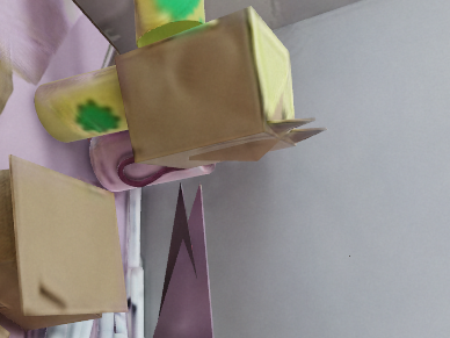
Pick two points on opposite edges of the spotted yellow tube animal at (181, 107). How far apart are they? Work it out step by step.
True size ~ 13.8 cm
Edges: (139, 163), (256, 12)
Size in the image = sqrt((256 - 139)**2 + (163 - 12)**2) = 191 px
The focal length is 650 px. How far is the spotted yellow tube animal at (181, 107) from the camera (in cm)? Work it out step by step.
Depth = focal length * true size / size in the image = 650 * 13.8 / 191 = 47.0 cm
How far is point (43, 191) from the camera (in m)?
0.421
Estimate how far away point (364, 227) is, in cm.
57.8
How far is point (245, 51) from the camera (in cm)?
45.4
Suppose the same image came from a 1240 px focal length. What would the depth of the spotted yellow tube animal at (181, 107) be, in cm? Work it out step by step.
Depth = focal length * true size / size in the image = 1240 * 13.8 / 191 = 89.6 cm
